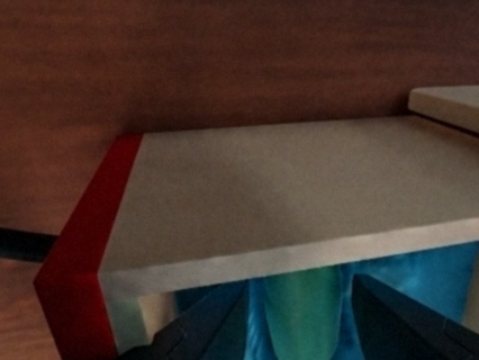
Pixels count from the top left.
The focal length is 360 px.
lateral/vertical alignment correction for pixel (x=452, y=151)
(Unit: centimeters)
Go 4.7 centimeters to the right and 4.1 centimeters up.
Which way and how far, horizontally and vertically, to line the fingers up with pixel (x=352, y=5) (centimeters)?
2.1 centimeters to the right and 8.9 centimeters up in the end effector's frame.
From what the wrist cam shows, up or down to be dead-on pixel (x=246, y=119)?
Go up to aim at pixel (x=246, y=119).
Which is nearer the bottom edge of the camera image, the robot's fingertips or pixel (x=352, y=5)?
The robot's fingertips are closer to the bottom edge than pixel (x=352, y=5).
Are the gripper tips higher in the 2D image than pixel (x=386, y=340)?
Yes.
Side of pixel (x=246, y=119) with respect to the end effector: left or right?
Confirmed: left.
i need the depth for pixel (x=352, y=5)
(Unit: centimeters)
About 12.9 centimeters from the camera.
